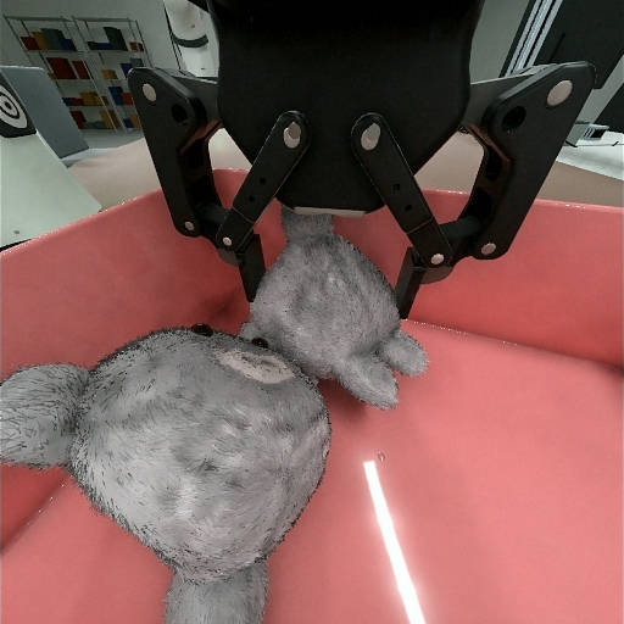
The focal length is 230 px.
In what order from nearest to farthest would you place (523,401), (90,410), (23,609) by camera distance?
(90,410), (23,609), (523,401)

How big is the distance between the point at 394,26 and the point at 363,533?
176 millimetres

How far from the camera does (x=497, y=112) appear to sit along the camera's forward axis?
6.8 centimetres

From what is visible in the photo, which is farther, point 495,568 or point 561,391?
point 561,391

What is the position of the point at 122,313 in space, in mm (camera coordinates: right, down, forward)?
(-106, 1, 128)

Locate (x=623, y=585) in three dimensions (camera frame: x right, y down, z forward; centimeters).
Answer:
(12.3, 10.8, 9.0)

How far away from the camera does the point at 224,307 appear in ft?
0.674

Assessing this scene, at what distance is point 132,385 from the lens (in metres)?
0.062

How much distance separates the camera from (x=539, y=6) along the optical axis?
55.7cm

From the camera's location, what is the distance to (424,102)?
69 millimetres

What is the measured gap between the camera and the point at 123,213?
120 mm

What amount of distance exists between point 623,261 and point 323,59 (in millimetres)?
181

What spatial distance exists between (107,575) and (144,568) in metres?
0.014

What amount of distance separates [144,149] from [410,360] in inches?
38.72

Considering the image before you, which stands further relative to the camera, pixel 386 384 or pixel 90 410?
pixel 386 384

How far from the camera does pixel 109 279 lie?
0.119 metres

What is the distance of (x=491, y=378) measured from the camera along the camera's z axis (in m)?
0.152
